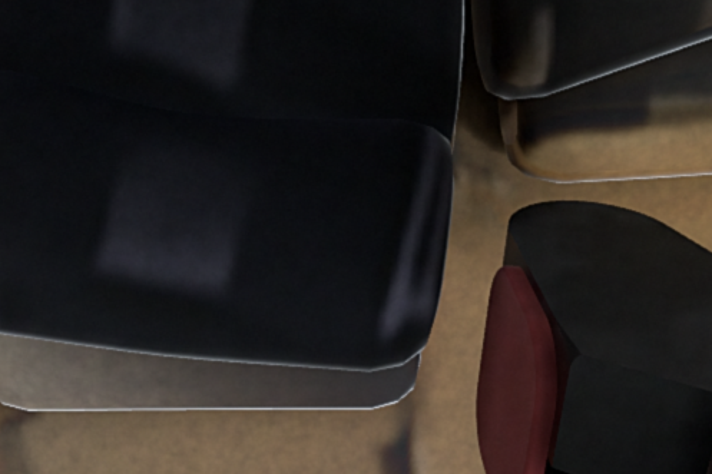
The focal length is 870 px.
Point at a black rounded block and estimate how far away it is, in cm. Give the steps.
Pixel: (100, 192)
Edges: (175, 356), (205, 114)
Size in the image = sqrt((205 - 175)^2 + (356 - 114)^2) = 244 px
Real size: about 3.7 cm
Depth = focal length * real size / size in the image = 870 * 3.7 / 244 = 13.2 cm
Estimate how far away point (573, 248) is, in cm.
12.8
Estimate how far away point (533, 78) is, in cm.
15.2
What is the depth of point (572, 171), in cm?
16.4
